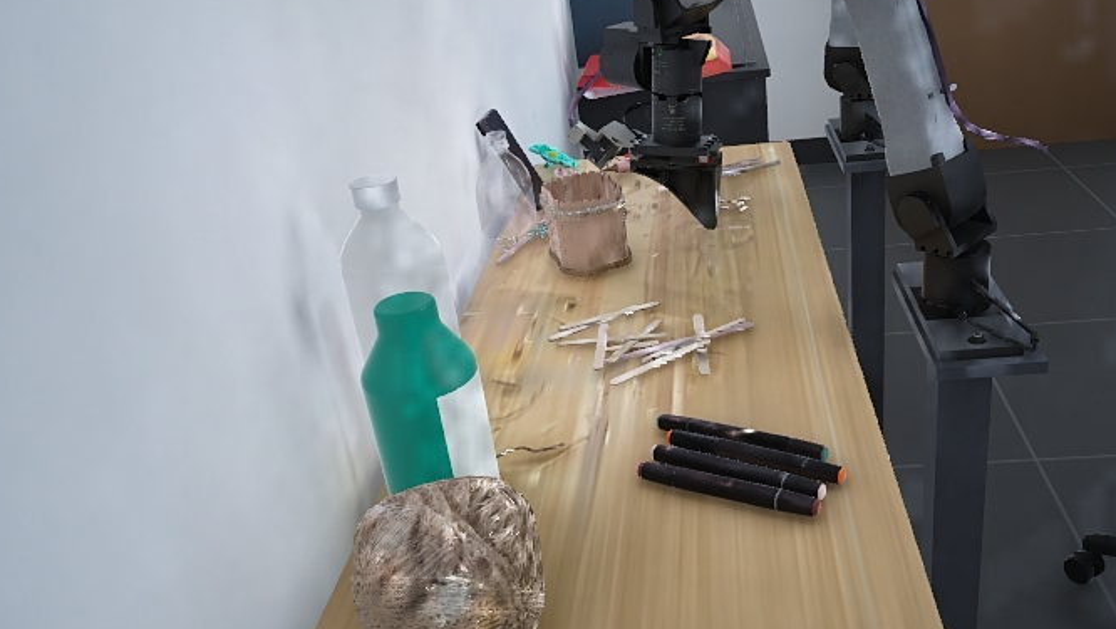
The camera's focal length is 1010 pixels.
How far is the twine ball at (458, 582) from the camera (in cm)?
58.7
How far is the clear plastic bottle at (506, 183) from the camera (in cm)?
133.5
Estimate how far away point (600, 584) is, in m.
0.696
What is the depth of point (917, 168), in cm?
93.1
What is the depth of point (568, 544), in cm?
74.1
